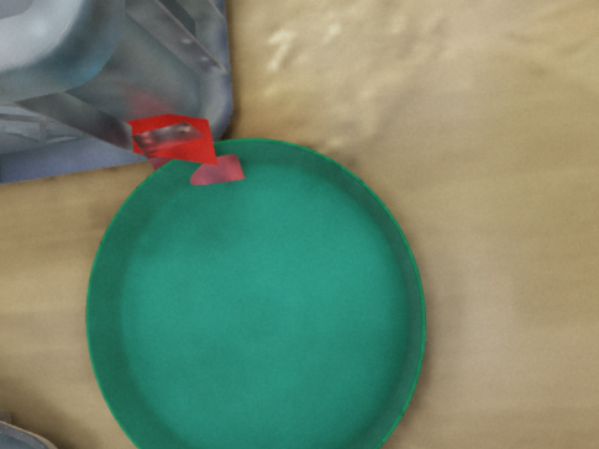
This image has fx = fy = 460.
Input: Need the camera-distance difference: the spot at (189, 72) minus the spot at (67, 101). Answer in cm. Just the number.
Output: 3.9
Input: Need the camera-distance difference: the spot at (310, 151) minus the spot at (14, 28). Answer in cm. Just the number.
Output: 7.0
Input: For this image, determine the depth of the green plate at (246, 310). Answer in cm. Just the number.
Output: 24.8
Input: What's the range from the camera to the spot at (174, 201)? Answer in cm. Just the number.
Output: 26.7
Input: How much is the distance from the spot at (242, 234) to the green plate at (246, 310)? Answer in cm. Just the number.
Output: 4.2
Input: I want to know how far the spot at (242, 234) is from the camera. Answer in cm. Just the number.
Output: 25.3
